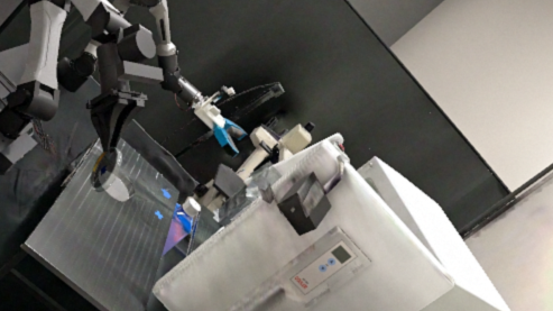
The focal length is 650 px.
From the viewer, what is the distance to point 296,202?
40.49 inches

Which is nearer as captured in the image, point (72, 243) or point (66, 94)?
point (72, 243)

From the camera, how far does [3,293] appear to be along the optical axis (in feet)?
3.790

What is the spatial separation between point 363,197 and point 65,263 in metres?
0.524

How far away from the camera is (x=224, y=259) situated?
114.7 centimetres

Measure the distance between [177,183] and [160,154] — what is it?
128mm

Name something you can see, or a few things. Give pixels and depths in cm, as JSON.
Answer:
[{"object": "petri dish", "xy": [101, 179], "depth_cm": 125.2}, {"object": "dark grey block", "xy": [297, 217], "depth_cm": 104.3}]

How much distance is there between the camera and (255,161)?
2.078 m

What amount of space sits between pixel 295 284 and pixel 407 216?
0.275 metres

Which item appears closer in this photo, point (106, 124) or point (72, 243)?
point (72, 243)

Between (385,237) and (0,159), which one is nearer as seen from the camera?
(385,237)

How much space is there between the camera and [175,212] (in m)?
1.582

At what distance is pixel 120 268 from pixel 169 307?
122mm

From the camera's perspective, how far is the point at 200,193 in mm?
2007

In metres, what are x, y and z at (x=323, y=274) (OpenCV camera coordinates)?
(0.083, 0.210, 1.133)

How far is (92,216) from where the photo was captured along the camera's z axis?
1263 mm

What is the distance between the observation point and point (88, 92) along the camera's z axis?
6.611 feet

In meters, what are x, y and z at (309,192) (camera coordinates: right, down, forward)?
(0.052, 0.060, 1.035)
